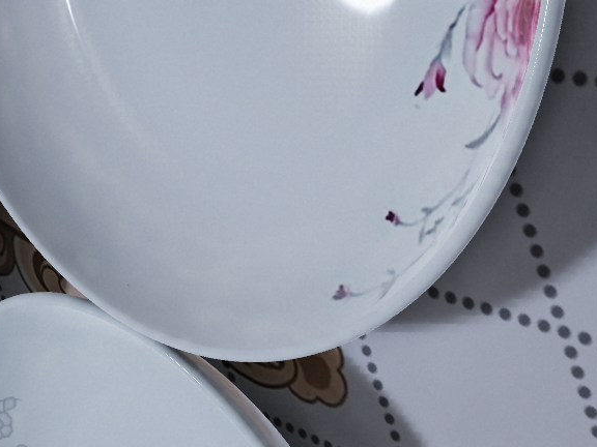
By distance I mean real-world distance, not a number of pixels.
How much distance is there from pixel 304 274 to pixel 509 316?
0.169 ft

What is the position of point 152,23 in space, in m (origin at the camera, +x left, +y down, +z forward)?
(0.040, -0.056, 0.251)

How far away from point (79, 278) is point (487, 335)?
4.58 inches

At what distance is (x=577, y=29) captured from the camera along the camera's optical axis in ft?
0.601

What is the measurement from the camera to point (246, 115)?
23.8cm

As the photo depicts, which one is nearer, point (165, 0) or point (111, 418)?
point (165, 0)

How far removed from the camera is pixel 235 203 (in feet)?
0.810

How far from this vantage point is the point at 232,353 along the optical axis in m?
0.223

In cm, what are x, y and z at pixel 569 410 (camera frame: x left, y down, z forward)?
(-6.3, 4.3, 20.8)

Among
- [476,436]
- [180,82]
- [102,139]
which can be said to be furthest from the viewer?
[102,139]

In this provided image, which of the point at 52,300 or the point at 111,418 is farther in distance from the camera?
the point at 111,418

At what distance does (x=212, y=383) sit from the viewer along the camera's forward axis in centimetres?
23.5

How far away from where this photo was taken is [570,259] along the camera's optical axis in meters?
0.198

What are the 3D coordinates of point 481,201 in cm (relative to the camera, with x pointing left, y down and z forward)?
(-3.4, -0.4, 16.6)

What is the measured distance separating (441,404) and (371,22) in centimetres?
9.8

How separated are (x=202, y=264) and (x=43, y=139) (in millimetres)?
69

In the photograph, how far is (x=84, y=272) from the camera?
260mm

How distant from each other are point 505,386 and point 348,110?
7.7 centimetres

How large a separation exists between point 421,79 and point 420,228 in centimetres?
3.3

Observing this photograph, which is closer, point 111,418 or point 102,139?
point 102,139

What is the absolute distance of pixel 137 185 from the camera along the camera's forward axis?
0.268 meters

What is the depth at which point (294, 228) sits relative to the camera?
0.764ft

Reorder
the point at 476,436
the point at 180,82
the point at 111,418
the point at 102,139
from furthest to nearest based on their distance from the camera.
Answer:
1. the point at 111,418
2. the point at 102,139
3. the point at 180,82
4. the point at 476,436
